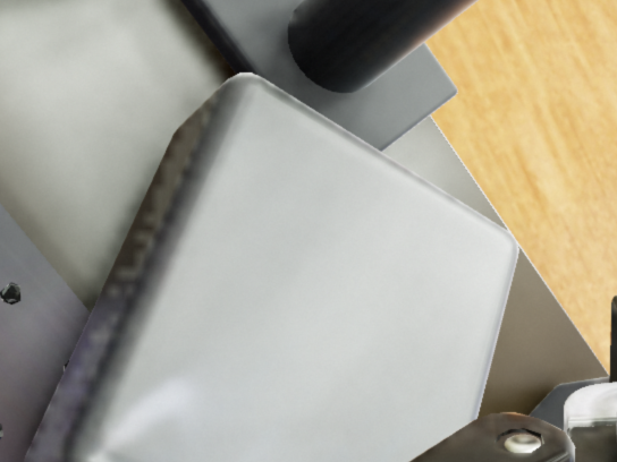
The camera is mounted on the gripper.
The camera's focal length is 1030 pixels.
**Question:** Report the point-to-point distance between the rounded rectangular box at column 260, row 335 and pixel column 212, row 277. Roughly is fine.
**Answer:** 2 cm

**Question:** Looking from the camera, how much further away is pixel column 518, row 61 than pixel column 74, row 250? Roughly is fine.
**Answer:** 111 cm

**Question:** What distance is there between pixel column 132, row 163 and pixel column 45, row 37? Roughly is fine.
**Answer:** 4 cm

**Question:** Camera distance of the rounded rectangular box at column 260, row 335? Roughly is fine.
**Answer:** 25 cm

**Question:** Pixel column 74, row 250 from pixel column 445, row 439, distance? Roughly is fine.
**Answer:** 20 cm

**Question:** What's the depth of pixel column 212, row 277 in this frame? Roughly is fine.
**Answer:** 25 cm

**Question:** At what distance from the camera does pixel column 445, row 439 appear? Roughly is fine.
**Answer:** 12 cm

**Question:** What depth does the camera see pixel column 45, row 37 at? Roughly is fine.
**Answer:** 31 cm

